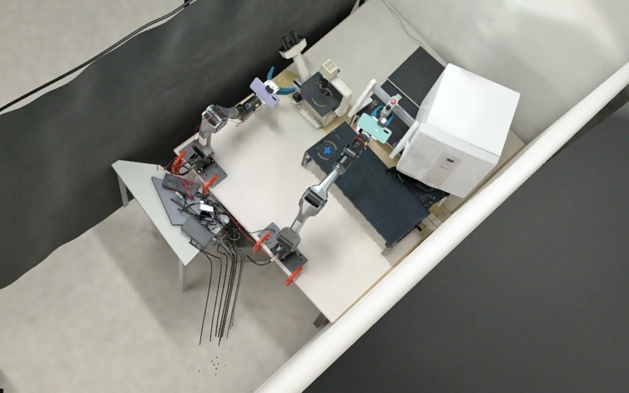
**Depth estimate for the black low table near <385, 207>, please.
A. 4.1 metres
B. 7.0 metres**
A

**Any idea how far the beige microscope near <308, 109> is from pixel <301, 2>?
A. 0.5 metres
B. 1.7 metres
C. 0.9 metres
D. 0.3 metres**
A

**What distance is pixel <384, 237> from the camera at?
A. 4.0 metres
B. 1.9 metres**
A

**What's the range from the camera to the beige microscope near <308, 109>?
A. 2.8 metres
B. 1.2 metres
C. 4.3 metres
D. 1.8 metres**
C

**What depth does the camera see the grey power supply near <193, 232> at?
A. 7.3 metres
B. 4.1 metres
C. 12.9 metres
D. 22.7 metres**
B

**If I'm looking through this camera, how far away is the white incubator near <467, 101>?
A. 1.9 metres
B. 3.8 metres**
B

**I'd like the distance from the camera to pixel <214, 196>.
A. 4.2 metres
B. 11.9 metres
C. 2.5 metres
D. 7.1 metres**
A

